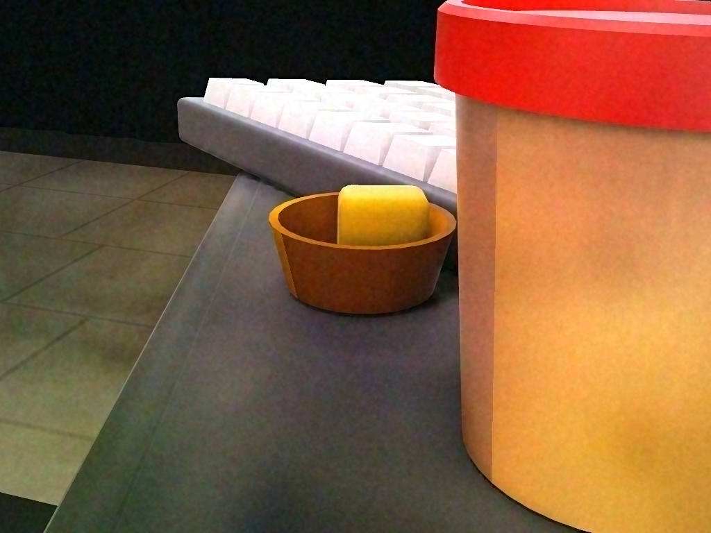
Tell me if the spot at column 266, row 279 is nearer to the camera than 90 mm. Write 1 for yes and 0 for no.
=> 0
In this picture, how far from the camera is the orange-brown dish located at column 385, row 273?
=> 165 mm
How far into the scene is the spot at column 41, row 271, counting from the camera?
=> 1531 mm
How far into the scene is the spot at column 624, row 57, counting from the camera?
=> 80 mm
How far is the orange-brown dish located at column 385, row 273 located from the spot at column 41, row 271?
=> 1493 mm
From the camera, how far is the spot at column 603, row 516?
=> 106 mm
Need to know how much deeper the spot at column 13, row 381 is than the spot at column 307, row 214.
=> 948 mm
